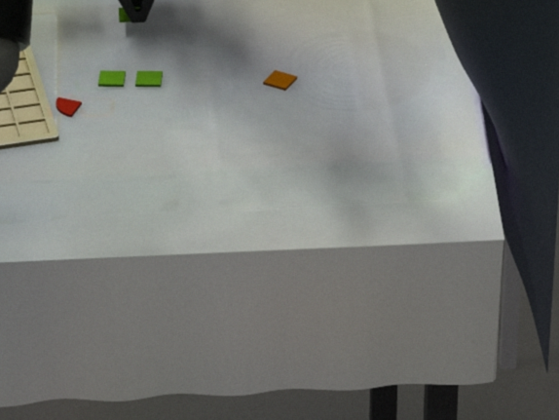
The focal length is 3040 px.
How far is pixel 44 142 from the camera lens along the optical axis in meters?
2.961

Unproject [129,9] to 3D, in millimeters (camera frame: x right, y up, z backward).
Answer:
(-153, 204, -3093)

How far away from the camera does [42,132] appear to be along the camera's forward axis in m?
2.973

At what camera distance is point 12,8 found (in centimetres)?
250.3

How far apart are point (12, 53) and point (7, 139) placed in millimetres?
450

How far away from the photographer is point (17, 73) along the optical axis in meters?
3.056

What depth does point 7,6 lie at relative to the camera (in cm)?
249.9

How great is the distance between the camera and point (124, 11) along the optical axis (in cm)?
312.1

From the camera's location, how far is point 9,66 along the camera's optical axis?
8.243ft

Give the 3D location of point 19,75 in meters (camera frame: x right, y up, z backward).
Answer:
(-0.261, 0.135, -3.056)

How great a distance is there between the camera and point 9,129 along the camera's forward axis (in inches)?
117.22

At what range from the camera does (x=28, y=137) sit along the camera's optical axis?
296.0 centimetres

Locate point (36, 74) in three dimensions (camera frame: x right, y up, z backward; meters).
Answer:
(-0.244, 0.136, -3.055)
